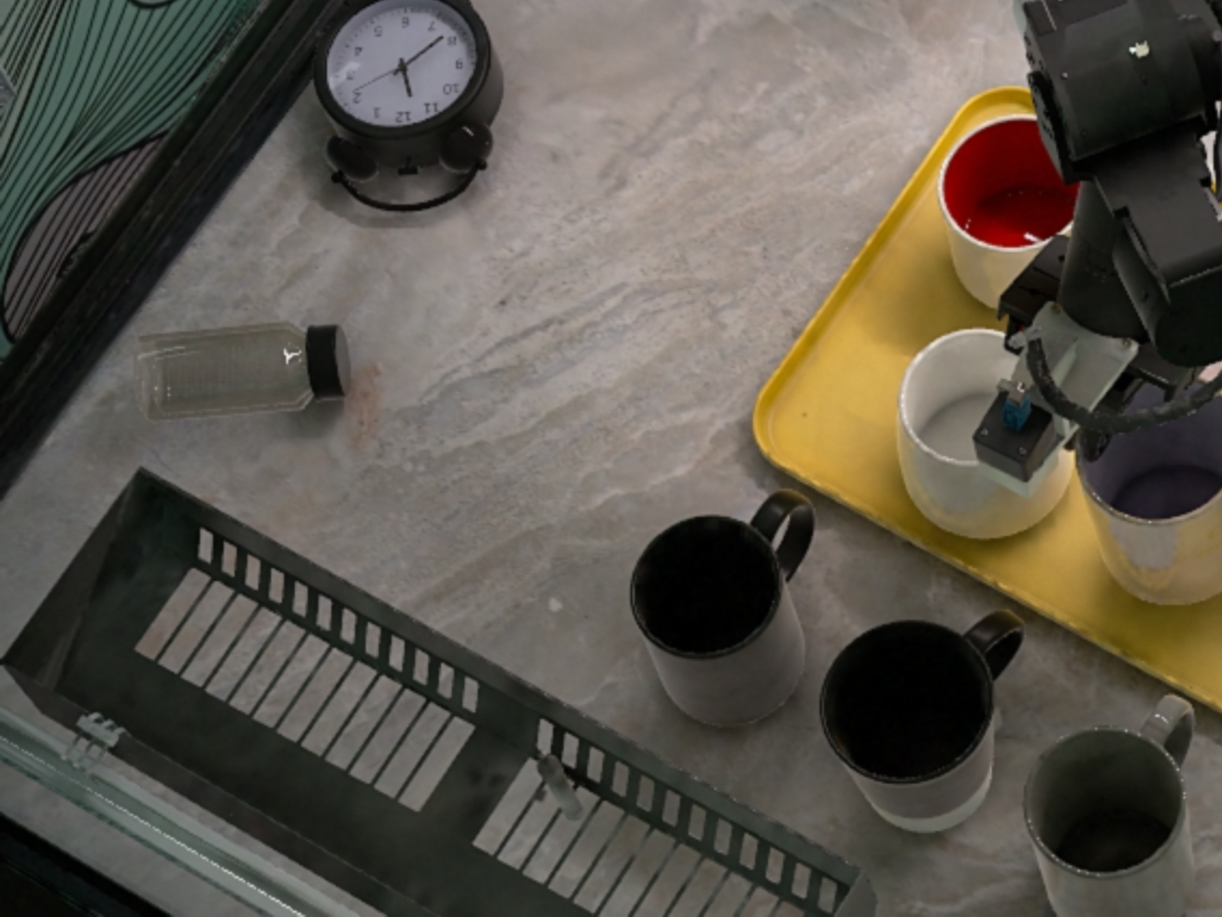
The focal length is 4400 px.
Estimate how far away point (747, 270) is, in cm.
246.4
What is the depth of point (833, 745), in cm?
222.2
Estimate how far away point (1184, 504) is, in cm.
231.9
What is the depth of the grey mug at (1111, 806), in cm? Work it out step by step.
Actual span: about 8.1 cm
Edges: (1022, 806), (1187, 806)
Span in the image = 1187 - 1022 = 165 px
Depth = focal length * actual span / span in the image = 4400 * 8.1 / 165 = 216.0 cm
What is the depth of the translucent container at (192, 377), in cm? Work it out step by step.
Actual span: about 9.6 cm
Edges: (133, 379), (307, 364)
Span in the image = sqrt((307 - 133)^2 + (379 - 364)^2) = 175 px
Depth = focal length * actual span / span in the image = 4400 * 9.6 / 175 = 241.4 cm
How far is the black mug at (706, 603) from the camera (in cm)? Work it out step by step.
Actual span: about 8.9 cm
Edges: (630, 597), (795, 610)
Span in the image = sqrt((795 - 630)^2 + (610 - 597)^2) = 166 px
Depth = focal length * actual span / span in the image = 4400 * 8.9 / 166 = 235.9 cm
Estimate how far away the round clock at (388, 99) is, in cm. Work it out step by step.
Actual span: about 10.4 cm
Edges: (323, 108), (503, 86)
Span in the image = sqrt((503 - 323)^2 + (108 - 86)^2) = 181 px
Depth = focal length * actual span / span in the image = 4400 * 10.4 / 181 = 252.8 cm
